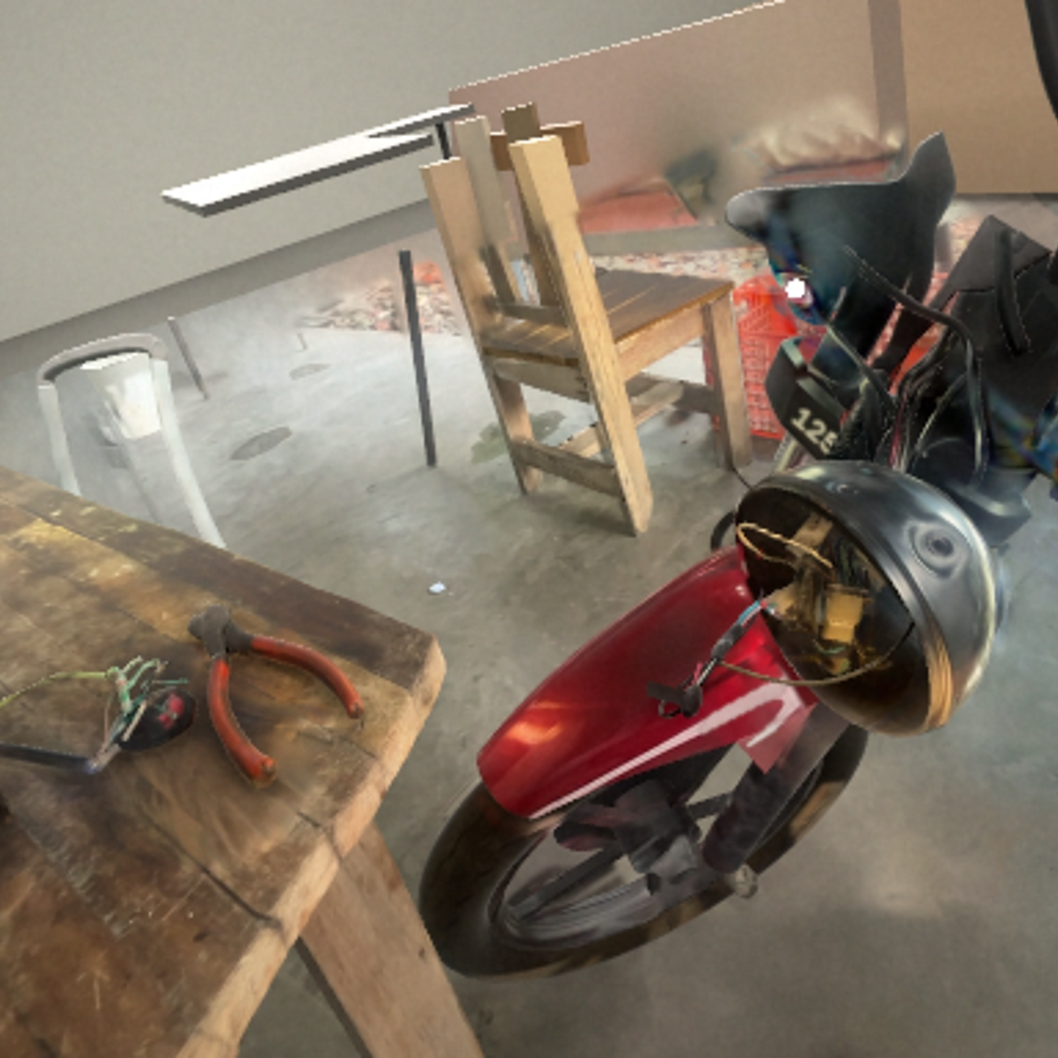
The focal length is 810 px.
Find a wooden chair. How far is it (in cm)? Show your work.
Position in the image: (566, 340)
Opposite edges: (477, 350), (705, 278)
Span in the image = √((705 - 477)² + (350 - 278)²) = 239 px
Physical span ≈ 62.3 cm
Depth = focal length · physical span / span in the image = 810 · 62.3 / 239 = 211.1 cm
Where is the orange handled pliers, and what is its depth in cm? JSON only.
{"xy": [216, 632], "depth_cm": 50.9}
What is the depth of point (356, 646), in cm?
47.7
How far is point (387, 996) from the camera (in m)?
0.647
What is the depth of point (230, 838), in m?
0.373
